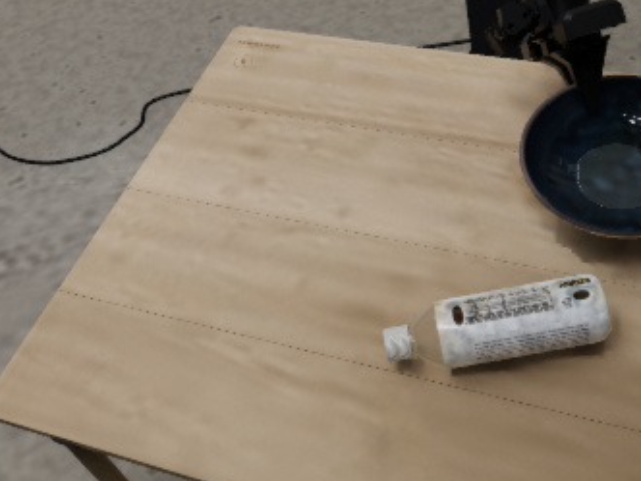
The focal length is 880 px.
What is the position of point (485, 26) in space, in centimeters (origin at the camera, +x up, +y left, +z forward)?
(31.8, -24.5, 128.7)

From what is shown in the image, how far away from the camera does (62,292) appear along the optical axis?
100.7 centimetres

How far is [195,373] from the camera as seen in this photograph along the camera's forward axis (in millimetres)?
902

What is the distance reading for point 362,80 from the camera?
1.113 metres

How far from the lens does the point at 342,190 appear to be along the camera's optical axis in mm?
1007

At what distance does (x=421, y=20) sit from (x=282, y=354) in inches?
45.68

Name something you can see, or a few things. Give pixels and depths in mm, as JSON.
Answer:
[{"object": "white bottle", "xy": [502, 311], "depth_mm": 788}, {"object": "dark blue ceramic bowl", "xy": [632, 155], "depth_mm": 893}]

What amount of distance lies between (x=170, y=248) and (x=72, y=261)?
2.316 feet

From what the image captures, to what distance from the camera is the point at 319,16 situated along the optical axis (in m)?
1.943

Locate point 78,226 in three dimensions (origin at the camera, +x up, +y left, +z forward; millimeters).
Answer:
(26, 449, 1710)

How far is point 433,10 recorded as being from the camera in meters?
1.874

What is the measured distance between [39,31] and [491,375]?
1.649 meters

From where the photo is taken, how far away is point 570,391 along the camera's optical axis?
794mm

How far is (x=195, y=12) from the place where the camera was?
2.046 metres

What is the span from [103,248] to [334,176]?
0.275m

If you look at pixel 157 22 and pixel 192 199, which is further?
pixel 157 22

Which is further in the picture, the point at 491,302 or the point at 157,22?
the point at 157,22

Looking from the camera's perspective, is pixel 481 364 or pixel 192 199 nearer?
pixel 481 364
